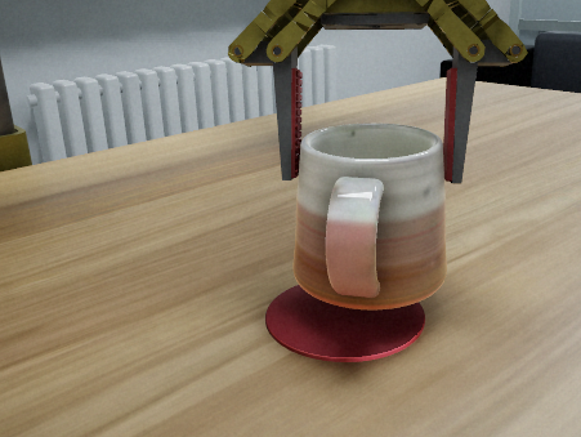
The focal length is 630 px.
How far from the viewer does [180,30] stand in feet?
6.383

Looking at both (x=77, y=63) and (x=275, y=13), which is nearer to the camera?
(x=275, y=13)

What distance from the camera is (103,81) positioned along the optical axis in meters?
1.735

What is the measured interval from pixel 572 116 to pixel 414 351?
0.577 m

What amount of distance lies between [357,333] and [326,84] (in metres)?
2.021

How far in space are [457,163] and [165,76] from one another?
1636mm

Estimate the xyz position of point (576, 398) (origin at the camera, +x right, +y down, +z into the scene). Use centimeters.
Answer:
(12.7, 8.0, 27.9)

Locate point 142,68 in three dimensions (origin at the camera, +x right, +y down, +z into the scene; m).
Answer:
(-0.433, -0.437, 1.859)

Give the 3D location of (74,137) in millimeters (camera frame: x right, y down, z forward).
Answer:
(-580, -218, 1711)

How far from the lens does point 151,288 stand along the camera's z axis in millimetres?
396

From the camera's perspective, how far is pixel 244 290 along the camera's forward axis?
38.8cm

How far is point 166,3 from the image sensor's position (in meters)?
1.893

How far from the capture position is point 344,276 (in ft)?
0.942

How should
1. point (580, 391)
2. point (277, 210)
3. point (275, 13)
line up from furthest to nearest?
point (277, 210) > point (275, 13) > point (580, 391)

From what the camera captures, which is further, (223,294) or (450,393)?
(223,294)

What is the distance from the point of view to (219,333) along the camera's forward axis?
1.127ft

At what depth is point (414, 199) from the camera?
0.990 ft

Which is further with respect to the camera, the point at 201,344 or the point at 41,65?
the point at 41,65

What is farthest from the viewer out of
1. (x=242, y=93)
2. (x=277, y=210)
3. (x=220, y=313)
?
(x=242, y=93)

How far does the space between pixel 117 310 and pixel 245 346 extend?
3.49 inches

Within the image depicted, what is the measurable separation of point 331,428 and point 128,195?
1.163ft

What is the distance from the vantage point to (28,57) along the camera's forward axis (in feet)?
5.515

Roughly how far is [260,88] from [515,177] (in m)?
1.597
